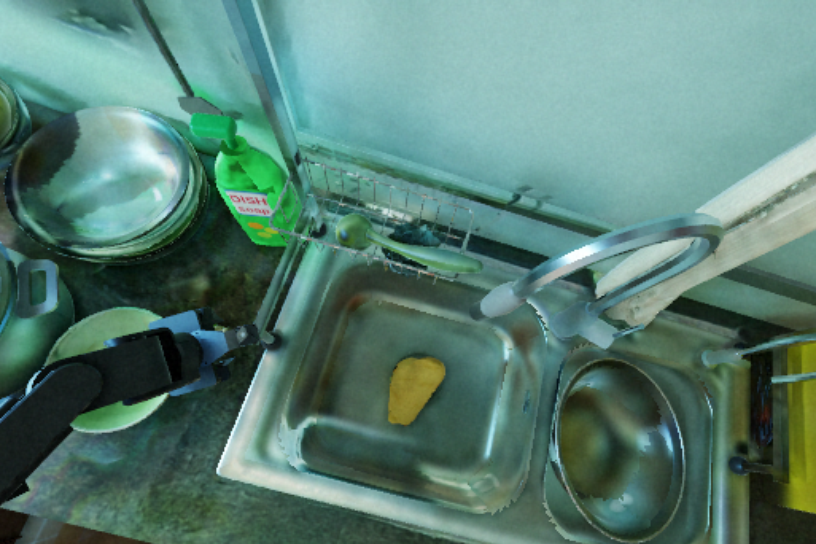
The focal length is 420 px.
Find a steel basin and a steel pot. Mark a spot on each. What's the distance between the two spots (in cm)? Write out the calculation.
Steel basin: pixel (622, 474), depth ~ 80.7 cm
Steel pot: pixel (24, 318), depth ~ 53.2 cm
Difference in the image plane ~ 92.1 cm
Depth difference = 80.7 - 53.2 = 27.5 cm
Total distance = sqrt(difference in the image plane**2 + depth difference**2) = sqrt(92.1**2 + 27.5**2) = 96.1 cm
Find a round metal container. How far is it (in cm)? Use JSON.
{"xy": [99, 190], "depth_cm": 66.4}
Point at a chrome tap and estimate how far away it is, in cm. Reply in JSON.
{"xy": [508, 296], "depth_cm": 44.1}
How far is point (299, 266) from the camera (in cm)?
72.0
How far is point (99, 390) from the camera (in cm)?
41.6
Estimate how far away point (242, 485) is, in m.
0.613
